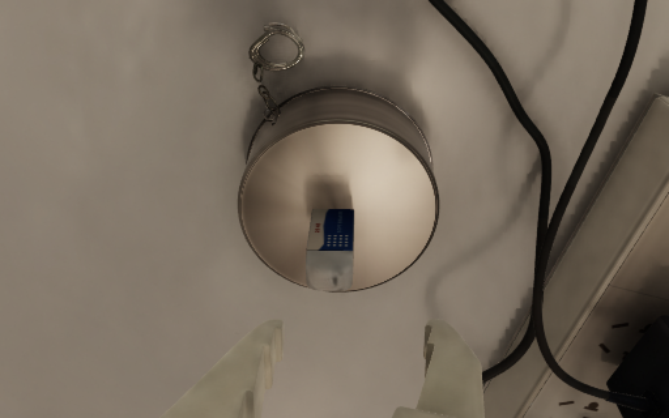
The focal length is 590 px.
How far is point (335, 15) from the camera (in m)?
0.22
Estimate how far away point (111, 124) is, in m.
0.24
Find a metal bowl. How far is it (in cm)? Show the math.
Location: (344, 146)
Endpoints: (239, 188), (437, 188)
Apparent size = 437 - 239 = 198 px
Actual size ≈ 7.3 cm
Distance = focal length * actual size / apparent size = 590 * 7.3 / 198 = 21.8 cm
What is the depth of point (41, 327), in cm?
30.0
